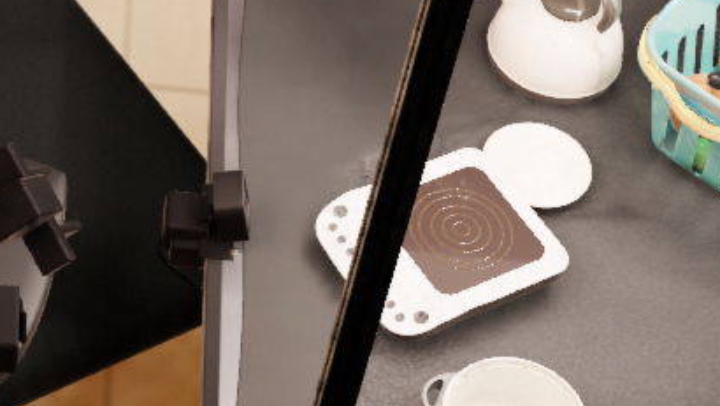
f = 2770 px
In this image, the depth of pixel (252, 285) is roughly 2.30 meters.
Relative to the camera, pixel (322, 306) sits at a depth of 2.30 meters.
The z-distance from the camera to pixel (692, 88) is 2.35 meters.
The distance between the lens and pixel (669, 234) is 2.41 meters.
From where the picture was taken, pixel (494, 211) is about 2.35 meters away.
Measured from the camera, pixel (492, 183) is 2.37 meters away.
